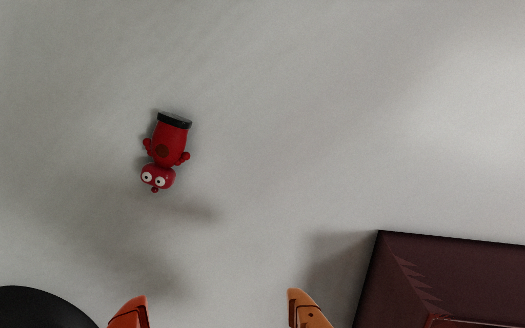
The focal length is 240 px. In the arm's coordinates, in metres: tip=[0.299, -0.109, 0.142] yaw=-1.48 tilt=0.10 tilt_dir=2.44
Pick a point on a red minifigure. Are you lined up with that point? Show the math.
Red minifigure: pixel (169, 145)
Going straight down, the gripper lands at: (262, 219)
Error right in the picture ~ -0.046 m
Error up in the picture ~ 0.048 m
Picture right, in the arm's axes = (cos(yaw), sin(yaw)) = (cos(-1.48), sin(-1.48)) = (0.091, -0.996)
Picture up, in the arm's axes = (-sin(yaw), cos(yaw)) = (0.996, 0.091)
Move = error right * picture right + error up * picture up = -0.046 * (0.091, -0.996) + 0.048 * (0.996, 0.091) = (0.044, 0.050) m
Target = tip + move = (0.299, -0.109) + (0.044, 0.050) = (0.343, -0.059) m
Length of the move = sqrt(0.044**2 + 0.050**2) = 0.067 m
Lined up (within 0.02 m)? 0.067 >= 0.02, so no
